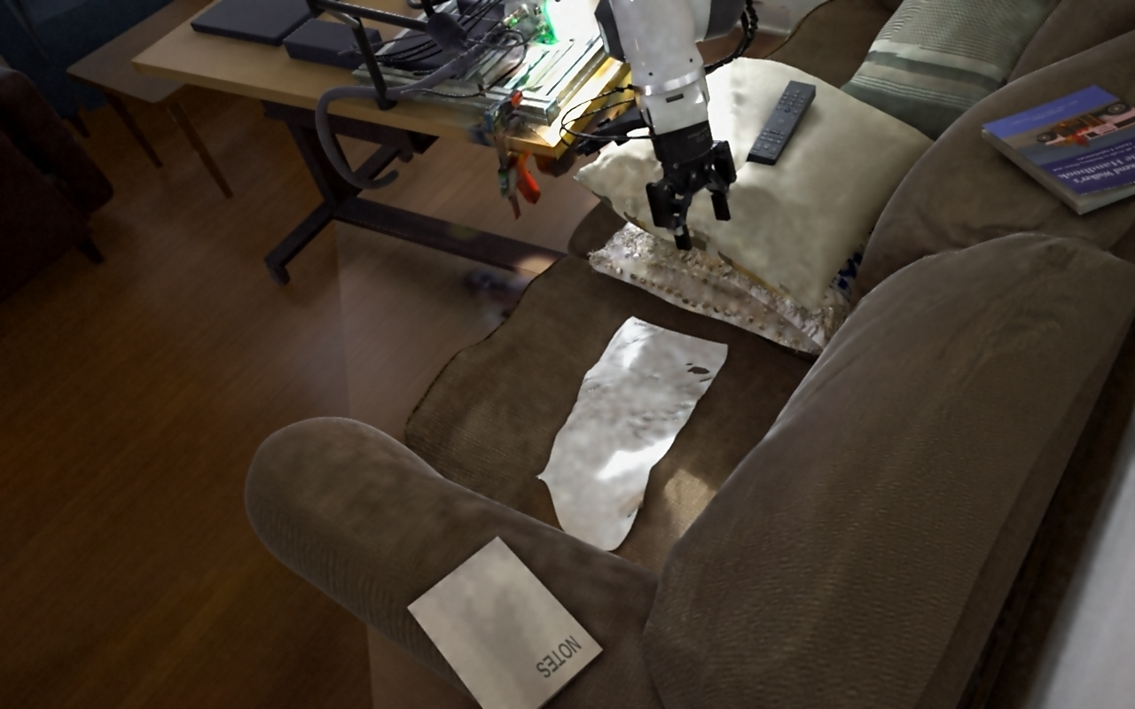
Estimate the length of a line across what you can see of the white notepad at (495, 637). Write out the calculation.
Real size ≈ 12.6 cm
Edge pixels: (456, 673), (548, 591)
Size in the image = sqrt((548 - 456)^2 + (673 - 591)^2) = 123 px
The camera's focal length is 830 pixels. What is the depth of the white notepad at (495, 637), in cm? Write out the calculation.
Distance = focal length * real size / size in the image = 830 * 12.6 / 123 = 85.0 cm
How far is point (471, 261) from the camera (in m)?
2.39
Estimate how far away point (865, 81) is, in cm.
171.3
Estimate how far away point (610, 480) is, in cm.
126.1
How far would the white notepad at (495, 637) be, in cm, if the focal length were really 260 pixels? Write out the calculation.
Distance = focal length * real size / size in the image = 260 * 12.6 / 123 = 26.6 cm
